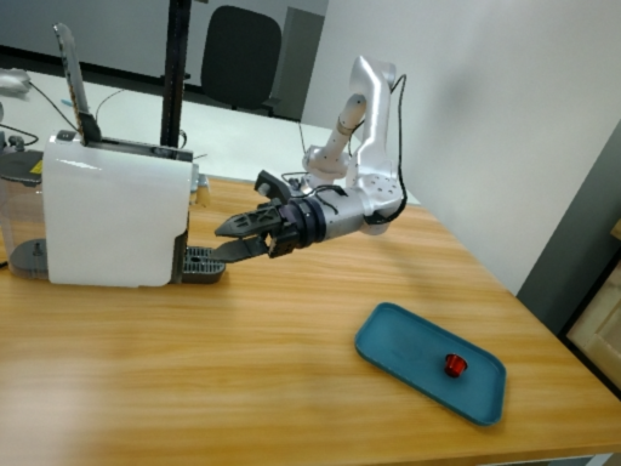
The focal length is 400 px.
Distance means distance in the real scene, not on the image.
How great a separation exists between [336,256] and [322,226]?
1.244 ft

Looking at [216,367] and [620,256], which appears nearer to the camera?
[216,367]

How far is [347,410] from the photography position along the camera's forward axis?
543mm

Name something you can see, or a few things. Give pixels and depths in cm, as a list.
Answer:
- white coffee machine (89, 174): 54.6 cm
- red coffee capsule (454, 365): 63.2 cm
- blue tray (388, 346): 67.1 cm
- drip grille (204, 253): 73.3 cm

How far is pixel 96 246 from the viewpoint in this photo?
59.8cm

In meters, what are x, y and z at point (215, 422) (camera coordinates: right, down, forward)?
(-0.114, 0.226, 0.481)

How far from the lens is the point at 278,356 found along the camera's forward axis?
1.959ft

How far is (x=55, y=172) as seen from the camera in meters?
0.534

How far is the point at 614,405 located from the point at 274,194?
0.675m

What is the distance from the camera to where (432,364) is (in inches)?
25.91

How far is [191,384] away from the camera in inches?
20.45

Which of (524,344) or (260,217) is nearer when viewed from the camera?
(260,217)

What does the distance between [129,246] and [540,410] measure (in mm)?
685

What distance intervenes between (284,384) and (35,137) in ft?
3.079

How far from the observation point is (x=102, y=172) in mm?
550

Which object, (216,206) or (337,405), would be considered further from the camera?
(216,206)

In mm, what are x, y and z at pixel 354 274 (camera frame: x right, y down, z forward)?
(93, 88, 844)

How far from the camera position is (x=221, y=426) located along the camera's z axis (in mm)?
479
